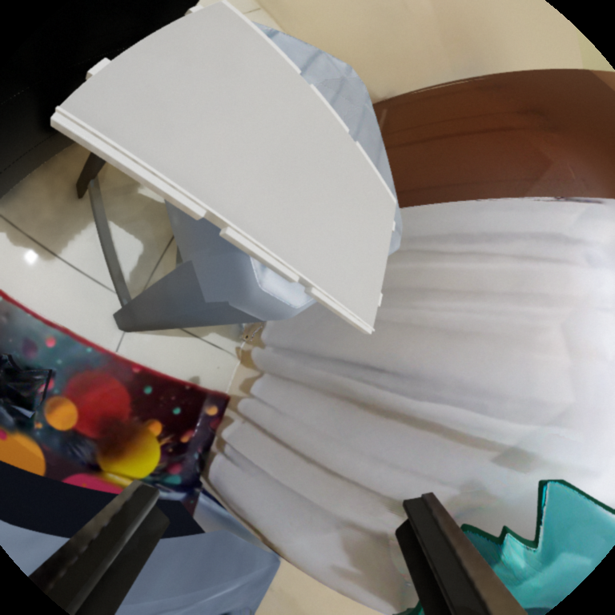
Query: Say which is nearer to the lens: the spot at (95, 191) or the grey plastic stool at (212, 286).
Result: That would be the grey plastic stool at (212, 286).
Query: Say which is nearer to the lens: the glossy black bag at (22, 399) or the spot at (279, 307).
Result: That would be the spot at (279, 307).
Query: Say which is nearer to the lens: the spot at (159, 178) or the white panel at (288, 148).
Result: That would be the spot at (159, 178).
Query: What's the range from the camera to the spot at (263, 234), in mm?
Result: Looks like 154 mm.
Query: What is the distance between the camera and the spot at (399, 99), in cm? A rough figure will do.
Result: Around 87 cm.
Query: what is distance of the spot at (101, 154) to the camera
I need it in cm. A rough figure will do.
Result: 8 cm, roughly.
